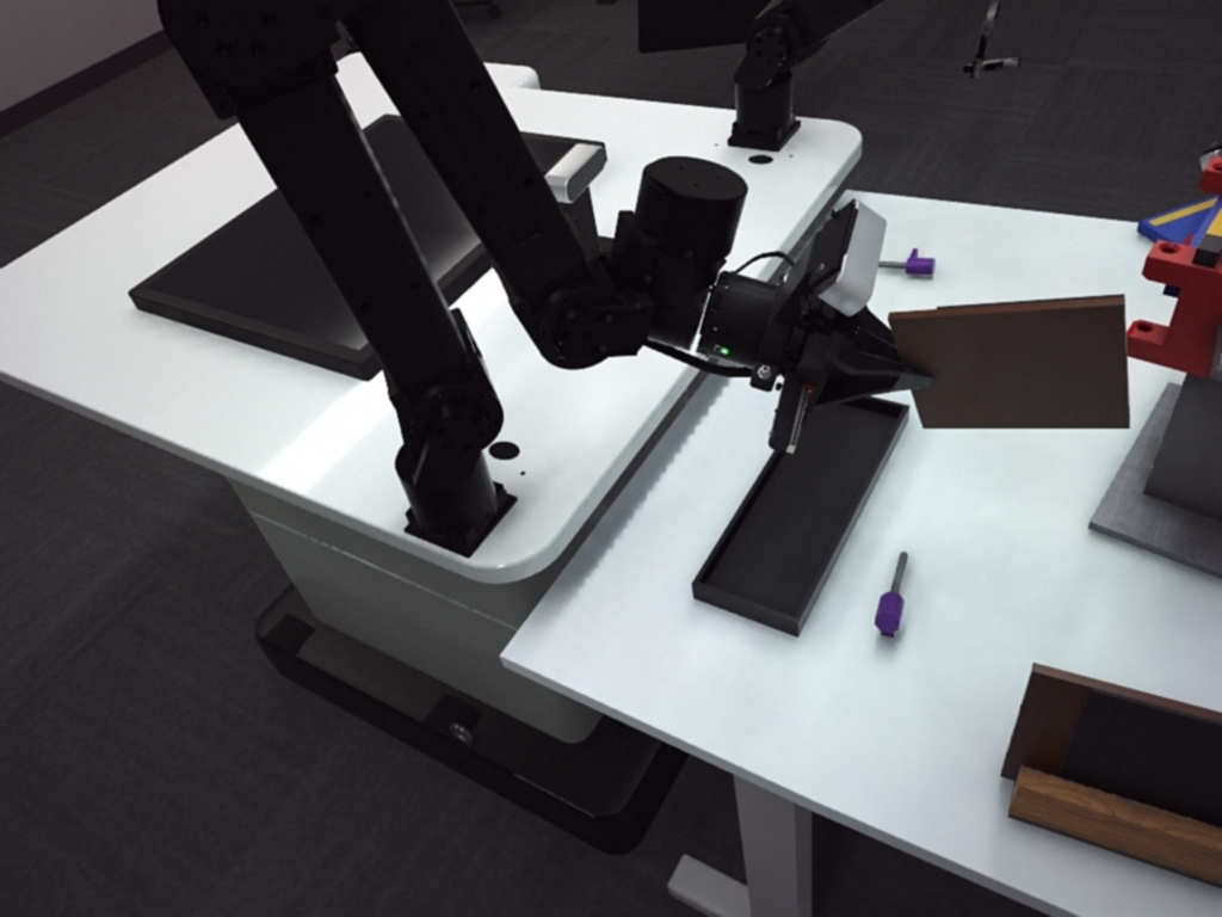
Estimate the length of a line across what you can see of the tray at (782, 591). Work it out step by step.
True size ≈ 8.7 cm
Edge pixels: (756, 478), (853, 528)
Size in pixels = √((853 - 756)² + (528 - 478)²) = 109 px
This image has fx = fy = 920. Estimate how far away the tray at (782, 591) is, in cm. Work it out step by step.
Distance = focal length × true size / size in pixels = 920 × 8.7 / 109 = 73.4 cm
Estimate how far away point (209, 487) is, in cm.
191.9
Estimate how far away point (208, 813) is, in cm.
138.5
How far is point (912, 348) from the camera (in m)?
0.57
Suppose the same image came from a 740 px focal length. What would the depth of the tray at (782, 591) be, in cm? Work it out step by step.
Distance = focal length × true size / size in pixels = 740 × 8.7 / 109 = 59.1 cm
